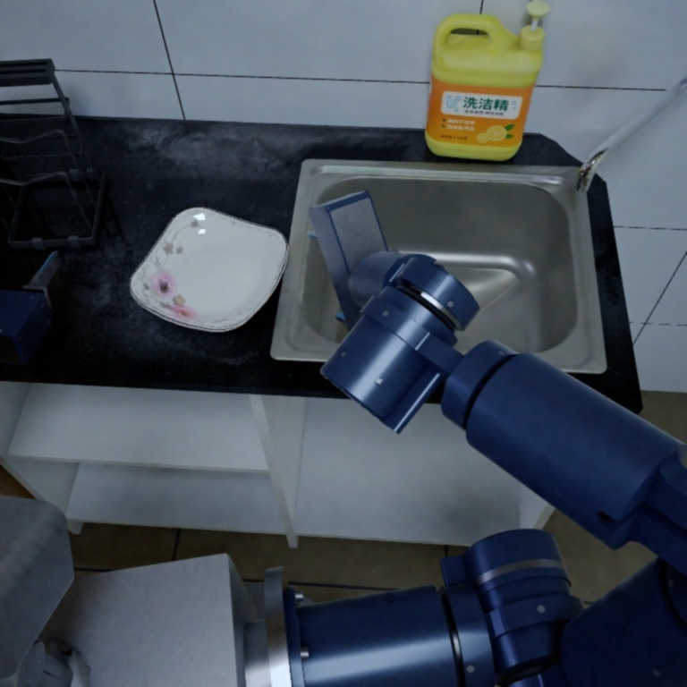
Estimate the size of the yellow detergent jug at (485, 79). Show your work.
Actual size ≈ 21.4 cm
Edge pixels: (479, 159), (490, 15)
Apparent size = √((490 − 479)² + (159 − 15)²) = 144 px
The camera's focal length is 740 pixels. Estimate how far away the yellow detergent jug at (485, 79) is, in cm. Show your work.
Depth = focal length × actual size ÷ apparent size = 740 × 21.4 ÷ 144 = 110.0 cm
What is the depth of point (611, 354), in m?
0.96
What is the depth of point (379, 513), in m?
1.57
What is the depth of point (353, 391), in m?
0.50
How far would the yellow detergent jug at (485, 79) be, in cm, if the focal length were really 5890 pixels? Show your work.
Depth = focal length × actual size ÷ apparent size = 5890 × 21.4 ÷ 144 = 875.3 cm
